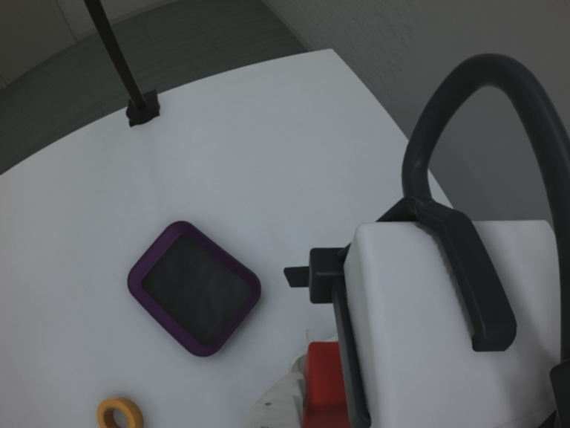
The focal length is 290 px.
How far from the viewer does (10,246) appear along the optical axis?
25.9 centimetres

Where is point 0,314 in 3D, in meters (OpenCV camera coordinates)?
(-0.359, 0.127, 0.219)

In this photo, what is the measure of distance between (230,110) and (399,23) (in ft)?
2.640

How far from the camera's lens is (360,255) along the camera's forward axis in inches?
1.04

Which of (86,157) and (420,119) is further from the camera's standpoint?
(86,157)

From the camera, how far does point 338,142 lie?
0.312m

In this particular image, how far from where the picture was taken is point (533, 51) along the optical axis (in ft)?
1.278

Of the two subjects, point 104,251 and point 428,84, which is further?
point 428,84

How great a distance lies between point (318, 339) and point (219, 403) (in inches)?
3.98

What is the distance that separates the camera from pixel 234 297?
0.771 feet

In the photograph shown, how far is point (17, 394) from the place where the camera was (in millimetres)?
180

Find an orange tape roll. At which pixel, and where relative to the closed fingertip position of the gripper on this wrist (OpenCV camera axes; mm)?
(107,414), offset (-172, 125, 94)

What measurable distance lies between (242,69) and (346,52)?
1.019 meters

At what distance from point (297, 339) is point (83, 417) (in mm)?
233

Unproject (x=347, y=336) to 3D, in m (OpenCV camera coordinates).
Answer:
(0.006, 0.012, 0.026)

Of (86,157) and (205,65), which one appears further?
(205,65)

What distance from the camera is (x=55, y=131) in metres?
1.334

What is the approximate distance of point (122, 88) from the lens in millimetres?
1448
